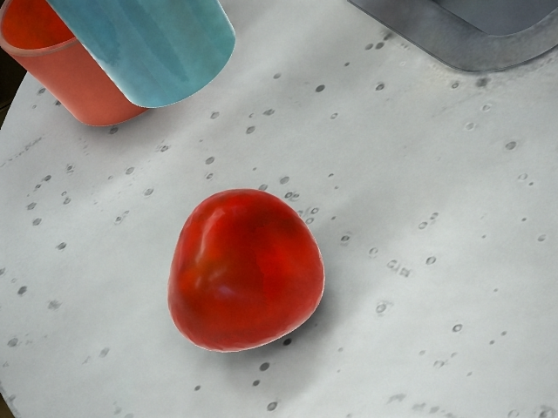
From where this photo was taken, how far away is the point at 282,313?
60.5 cm

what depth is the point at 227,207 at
61.0 cm

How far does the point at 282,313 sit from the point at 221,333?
1.7 cm

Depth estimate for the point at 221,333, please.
60.6 cm

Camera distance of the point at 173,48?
64.9 cm

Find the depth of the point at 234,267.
60.0 cm

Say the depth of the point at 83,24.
64.3 cm

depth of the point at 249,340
60.8 cm

